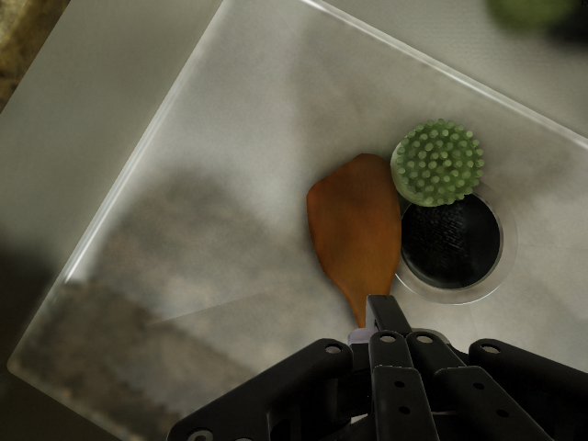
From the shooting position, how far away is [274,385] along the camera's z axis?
9.9 cm

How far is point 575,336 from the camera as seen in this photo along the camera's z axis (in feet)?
0.998

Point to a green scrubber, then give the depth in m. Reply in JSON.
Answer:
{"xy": [449, 170], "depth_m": 0.285}

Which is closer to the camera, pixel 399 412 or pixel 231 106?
pixel 399 412

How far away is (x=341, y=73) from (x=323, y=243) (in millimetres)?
145

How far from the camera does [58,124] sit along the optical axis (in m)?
0.221

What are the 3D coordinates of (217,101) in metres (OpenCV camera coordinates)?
(-0.065, -0.100, 0.319)

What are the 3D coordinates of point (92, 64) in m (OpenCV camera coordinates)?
(-0.118, -0.091, 0.221)

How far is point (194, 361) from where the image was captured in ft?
1.007

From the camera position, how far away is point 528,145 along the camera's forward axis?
0.312 meters

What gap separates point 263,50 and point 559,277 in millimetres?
309

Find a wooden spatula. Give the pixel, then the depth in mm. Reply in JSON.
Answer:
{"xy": [368, 215], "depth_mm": 305}

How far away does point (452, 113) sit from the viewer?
1.035 feet

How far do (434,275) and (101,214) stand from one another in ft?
0.931

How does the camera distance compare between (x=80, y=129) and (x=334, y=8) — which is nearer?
(x=80, y=129)

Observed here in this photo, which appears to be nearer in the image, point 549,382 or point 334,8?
point 549,382

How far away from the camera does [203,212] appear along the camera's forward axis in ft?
1.032

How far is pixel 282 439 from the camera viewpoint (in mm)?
103
